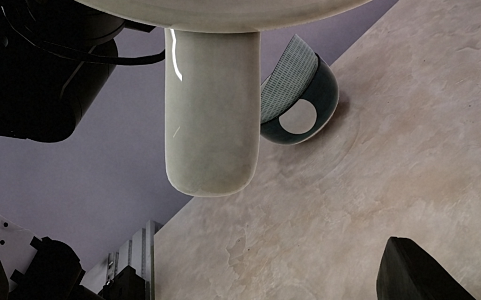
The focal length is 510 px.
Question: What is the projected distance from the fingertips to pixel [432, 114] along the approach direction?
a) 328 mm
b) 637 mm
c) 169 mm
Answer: a)

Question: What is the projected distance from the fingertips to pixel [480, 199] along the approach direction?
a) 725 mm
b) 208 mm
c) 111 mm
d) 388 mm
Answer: b)

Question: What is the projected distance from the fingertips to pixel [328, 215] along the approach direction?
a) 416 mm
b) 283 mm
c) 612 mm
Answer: b)

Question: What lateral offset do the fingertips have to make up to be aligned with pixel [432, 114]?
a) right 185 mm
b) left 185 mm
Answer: a)

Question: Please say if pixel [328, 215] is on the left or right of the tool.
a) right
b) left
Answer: a)

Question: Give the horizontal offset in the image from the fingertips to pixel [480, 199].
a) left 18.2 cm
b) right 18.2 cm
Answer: b)

